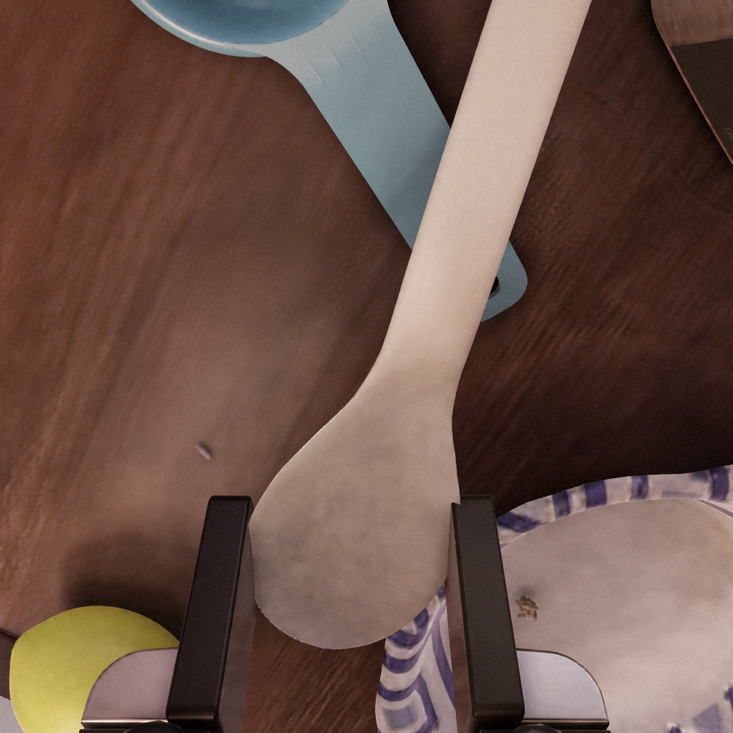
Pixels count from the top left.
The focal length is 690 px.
The surface at 726,686 and the wooden spoon at 316,572 sit about 181 mm from each other.
The surface at 681,183 and the surface at 139,242 sit about 144 mm from each other.
The surface at 220,499 and the surface at 714,169 sit about 148 mm from each other.
The surface at 197,99 and the surface at 65,114 sit about 34 mm from each other.
